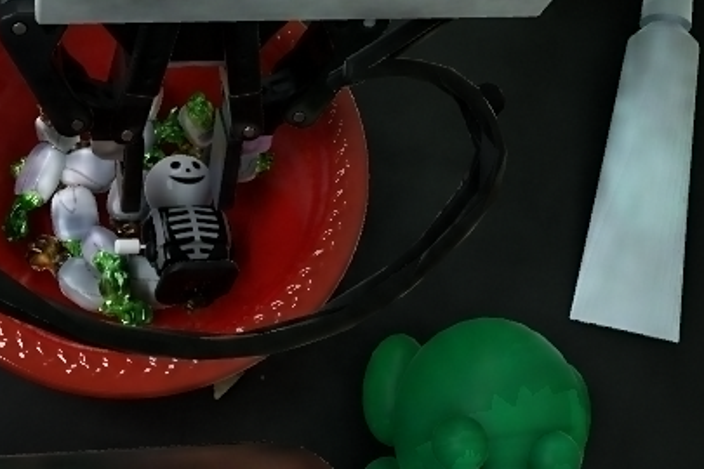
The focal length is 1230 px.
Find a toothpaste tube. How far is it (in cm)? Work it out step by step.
Pixel: (619, 263)
Opposite edges: (623, 331), (691, 9)
Span in the image = sqrt((691 - 623)**2 + (331 - 9)**2) = 329 px
Actual span ~ 14.5 cm
Distance = focal length * actual span / span in the image = 1230 * 14.5 / 329 = 54.2 cm
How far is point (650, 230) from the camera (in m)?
0.509
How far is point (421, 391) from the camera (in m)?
0.432
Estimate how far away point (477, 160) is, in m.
0.347
